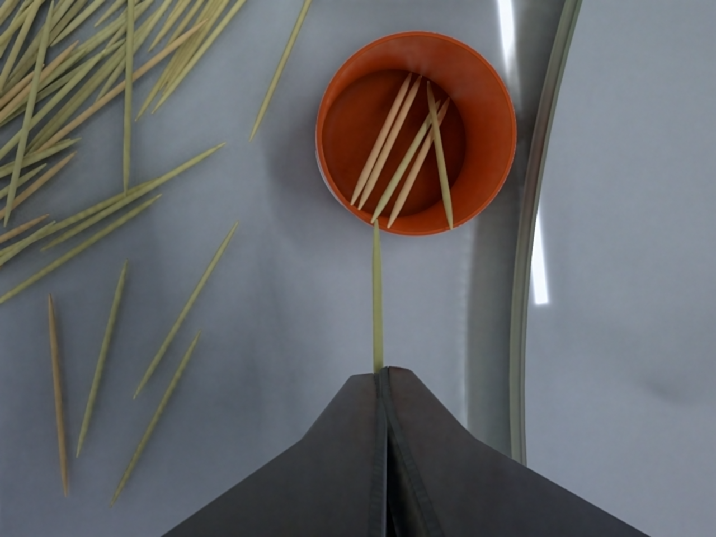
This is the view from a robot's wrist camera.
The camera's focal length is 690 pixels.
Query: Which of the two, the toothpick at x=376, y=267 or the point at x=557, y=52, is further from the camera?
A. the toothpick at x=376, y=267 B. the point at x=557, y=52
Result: B
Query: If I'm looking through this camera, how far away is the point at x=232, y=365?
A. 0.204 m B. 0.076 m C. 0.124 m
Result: A
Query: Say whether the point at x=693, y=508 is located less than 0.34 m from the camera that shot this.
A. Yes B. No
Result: A
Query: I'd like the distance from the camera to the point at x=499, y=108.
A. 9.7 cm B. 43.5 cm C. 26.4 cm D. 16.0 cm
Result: D
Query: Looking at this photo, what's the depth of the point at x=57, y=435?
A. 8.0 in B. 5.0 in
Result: A
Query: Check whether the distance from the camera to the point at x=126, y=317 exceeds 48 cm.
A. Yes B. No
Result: B
